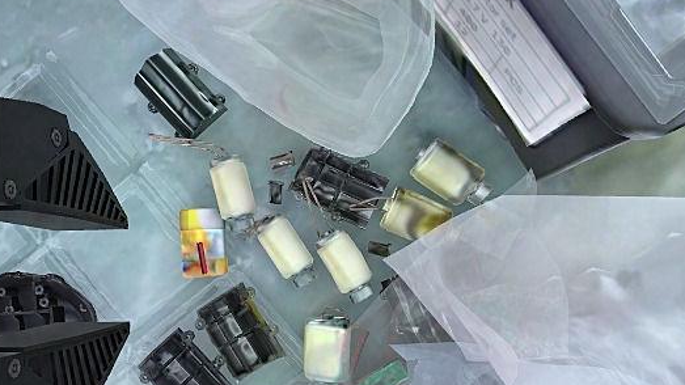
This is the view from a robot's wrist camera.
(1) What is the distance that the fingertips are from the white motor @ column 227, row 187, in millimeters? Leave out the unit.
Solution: 70
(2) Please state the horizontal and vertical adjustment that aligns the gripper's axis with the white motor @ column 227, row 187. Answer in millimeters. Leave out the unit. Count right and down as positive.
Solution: [40, -38]
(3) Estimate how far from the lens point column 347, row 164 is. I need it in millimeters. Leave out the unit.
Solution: 251
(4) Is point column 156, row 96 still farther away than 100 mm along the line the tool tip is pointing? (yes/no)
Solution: No
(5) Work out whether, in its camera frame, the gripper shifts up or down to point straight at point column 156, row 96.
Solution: up
